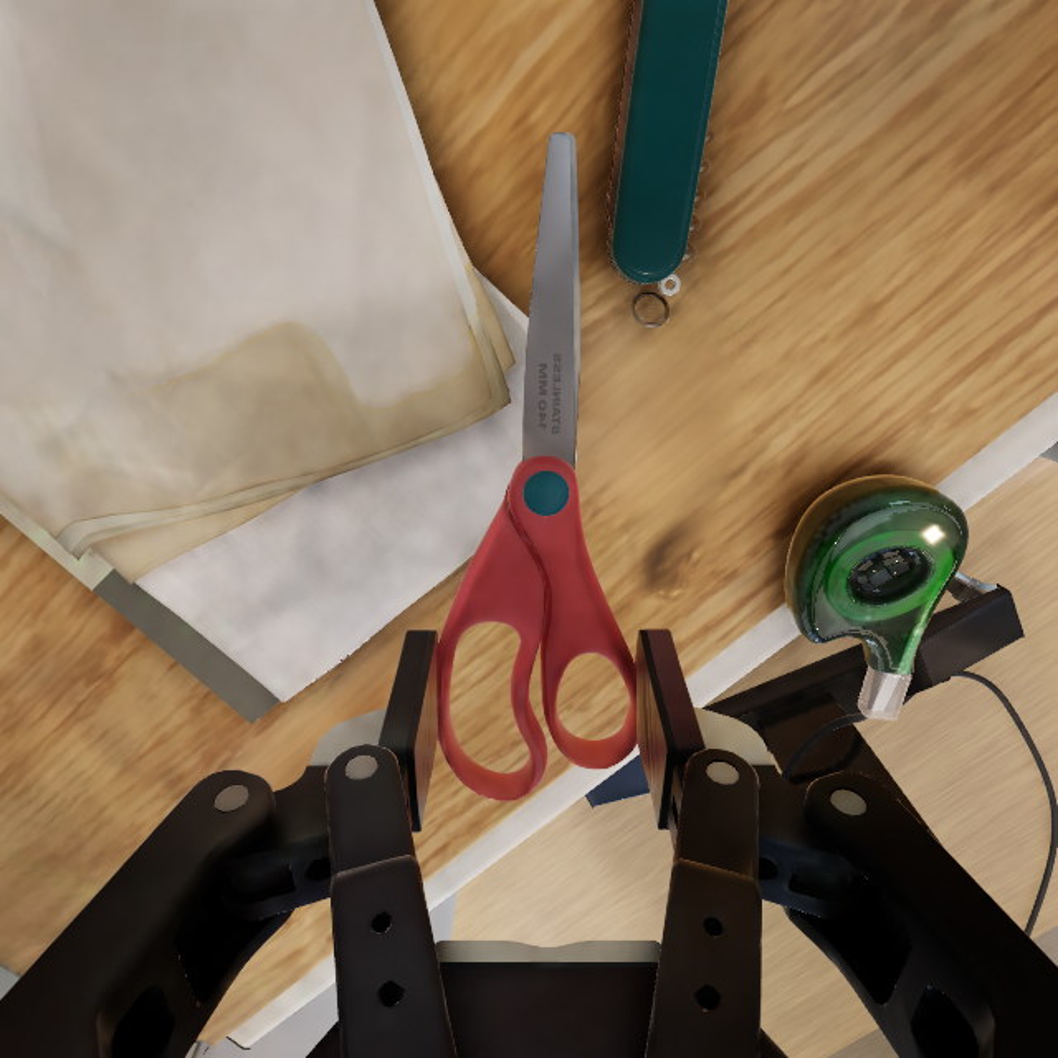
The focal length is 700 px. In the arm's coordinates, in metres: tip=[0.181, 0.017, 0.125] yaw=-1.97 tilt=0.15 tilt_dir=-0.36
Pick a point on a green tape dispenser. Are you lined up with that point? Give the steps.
Green tape dispenser: at (880, 581)
Where the gripper would land: (536, 552)
Gap right in the image ≈ 0.105 m
Gap up in the image ≈ -0.005 m
Image right, in the arm's axes = (cos(yaw), sin(yaw)) = (cos(-1.97), sin(-1.97)) = (-0.389, -0.921)
Image up, in the arm's axes = (-sin(yaw), cos(yaw)) = (0.921, -0.389)
Move = gap right × image right + gap up × image up = 0.105 × (-0.389, -0.921) + (-0.005) × (0.921, -0.389) = (-0.045, -0.095) m
Goal = tip + move = (0.181, 0.017) + (-0.045, -0.095) = (0.136, -0.078) m
Length of the move = √((-0.045)² + (-0.095)²) = 0.105 m
Lined up (within 0.02 m)? 0.105 ≥ 0.02, so no
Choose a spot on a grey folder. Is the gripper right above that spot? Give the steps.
Grey folder: at (195, 660)
Where the gripper would land: (536, 552)
Gap right in the image ≈ -0.113 m
Gap up in the image ≈ -0.037 m
Image right, in the arm's axes = (cos(yaw), sin(yaw)) = (cos(-1.97), sin(-1.97)) = (-0.389, -0.921)
Image up, in the arm's axes = (-sin(yaw), cos(yaw)) = (0.921, -0.389)
Move = gap right × image right + gap up × image up = -0.113 × (-0.389, -0.921) + (-0.037) × (0.921, -0.389) = (0.010, 0.118) m
Goal = tip + move = (0.181, 0.017) + (0.010, 0.118) = (0.191, 0.135) m
Length of the move = √(0.010² + 0.118²) = 0.118 m
Lined up (within 0.02 m)? 0.118 ≥ 0.02, so no
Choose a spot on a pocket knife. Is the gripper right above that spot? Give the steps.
Pocket knife: at (665, 205)
Where the gripper would land: (536, 552)
Gap right in the image ≈ 0.032 m
Gap up in the image ≈ 0.101 m
Image right, in the arm's axes = (cos(yaw), sin(yaw)) = (cos(-1.97), sin(-1.97)) = (-0.389, -0.921)
Image up, in the arm's axes = (-sin(yaw), cos(yaw)) = (0.921, -0.389)
Move = gap right × image right + gap up × image up = 0.032 × (-0.389, -0.921) + 0.101 × (0.921, -0.389) = (0.081, -0.069) m
Goal = tip + move = (0.181, 0.017) + (0.081, -0.069) = (0.262, -0.052) m
Length of the move = √(0.081² + (-0.069)²) = 0.106 m
Lined up (within 0.02 m)? 0.106 ≥ 0.02, so no
